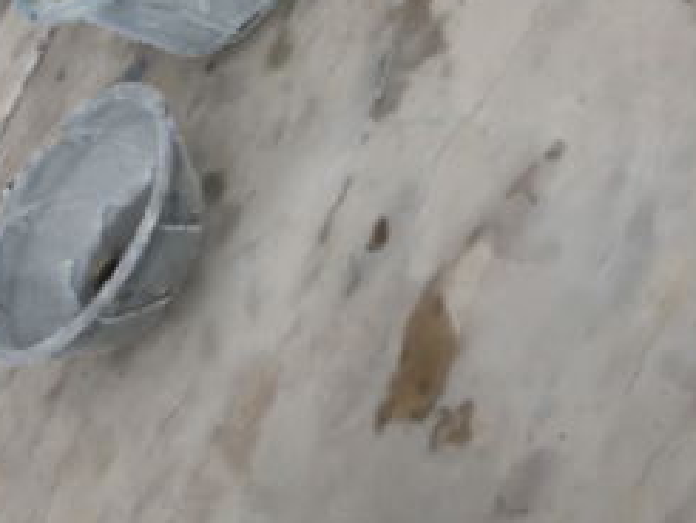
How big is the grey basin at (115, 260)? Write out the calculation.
Actual size ~ 42.0 cm
Edges: (30, 363), (163, 97)
Apparent size = sqrt((163 - 30)**2 + (363 - 97)**2) = 297 px
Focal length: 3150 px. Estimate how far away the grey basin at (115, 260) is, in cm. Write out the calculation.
Distance = focal length * actual size / apparent size = 3150 * 42.0 / 297 = 445.5 cm
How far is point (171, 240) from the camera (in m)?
4.399
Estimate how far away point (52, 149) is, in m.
4.688
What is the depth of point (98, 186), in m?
4.703
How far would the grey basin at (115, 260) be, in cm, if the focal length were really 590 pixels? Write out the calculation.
Distance = focal length * actual size / apparent size = 590 * 42.0 / 297 = 83.4 cm
